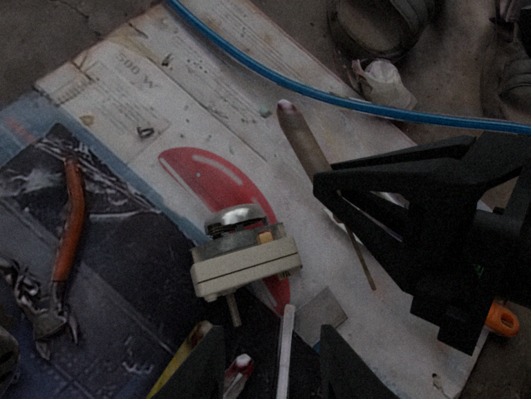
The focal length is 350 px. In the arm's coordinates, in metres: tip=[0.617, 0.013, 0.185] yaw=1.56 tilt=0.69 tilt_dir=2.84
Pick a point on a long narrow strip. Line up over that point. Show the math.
Long narrow strip: pixel (283, 382)
Where the gripper would land: (221, 311)
Error right in the image ≈ 0.043 m
Error up in the image ≈ -0.048 m
Image right, in the arm's axes = (cos(yaw), sin(yaw)) = (cos(1.56), sin(1.56)) = (0.011, 1.000)
Image up, in the arm's axes = (-sin(yaw), cos(yaw)) = (-1.000, 0.011)
Move = error right * image right + error up * image up = 0.043 * (0.011, 1.000) + (-0.048) * (-1.000, 0.011) = (0.048, 0.042) m
New position = tip + move = (0.617, 0.013) + (0.048, 0.042) = (0.665, 0.055) m
Distance to move = sqrt(0.048^2 + 0.042^2) = 0.064 m
Already lined up (within 0.02 m)? 0.064 >= 0.02, so no
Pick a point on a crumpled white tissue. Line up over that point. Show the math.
Crumpled white tissue: pixel (377, 84)
Where the gripper would land: (221, 311)
Error right in the image ≈ 0.132 m
Error up in the image ≈ 0.189 m
Image right, in the arm's axes = (cos(yaw), sin(yaw)) = (cos(1.56), sin(1.56)) = (0.011, 1.000)
Image up, in the arm's axes = (-sin(yaw), cos(yaw)) = (-1.000, 0.011)
Move = error right * image right + error up * image up = 0.132 * (0.011, 1.000) + 0.189 * (-1.000, 0.011) = (-0.188, 0.134) m
New position = tip + move = (0.617, 0.013) + (-0.188, 0.134) = (0.429, 0.147) m
Distance to move = sqrt((-0.188)^2 + 0.134^2) = 0.231 m
Already lined up (within 0.02 m)? 0.231 >= 0.02, so no
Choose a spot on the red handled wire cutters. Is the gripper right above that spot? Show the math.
Red handled wire cutters: pixel (20, 287)
Where the gripper would land: (221, 311)
Error right in the image ≈ -0.129 m
Error up in the image ≈ 0.018 m
Image right, in the arm's axes = (cos(yaw), sin(yaw)) = (cos(1.56), sin(1.56)) = (0.011, 1.000)
Image up, in the arm's axes = (-sin(yaw), cos(yaw)) = (-1.000, 0.011)
Move = error right * image right + error up * image up = -0.129 * (0.011, 1.000) + 0.018 * (-1.000, 0.011) = (-0.019, -0.129) m
New position = tip + move = (0.617, 0.013) + (-0.019, -0.129) = (0.598, -0.116) m
Distance to move = sqrt((-0.019)^2 + (-0.129)^2) = 0.130 m
Lined up (within 0.02 m)? 0.130 >= 0.02, so no
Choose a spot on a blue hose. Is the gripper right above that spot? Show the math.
Blue hose: pixel (510, 125)
Where the gripper would land: (221, 311)
Error right in the image ≈ 0.233 m
Error up in the image ≈ 0.146 m
Image right, in the arm's axes = (cos(yaw), sin(yaw)) = (cos(1.56), sin(1.56)) = (0.011, 1.000)
Image up, in the arm's axes = (-sin(yaw), cos(yaw)) = (-1.000, 0.011)
Move = error right * image right + error up * image up = 0.233 * (0.011, 1.000) + 0.146 * (-1.000, 0.011) = (-0.143, 0.235) m
New position = tip + move = (0.617, 0.013) + (-0.143, 0.235) = (0.474, 0.248) m
Distance to move = sqrt((-0.143)^2 + 0.235^2) = 0.275 m
Lined up (within 0.02 m)? 0.275 >= 0.02, so no
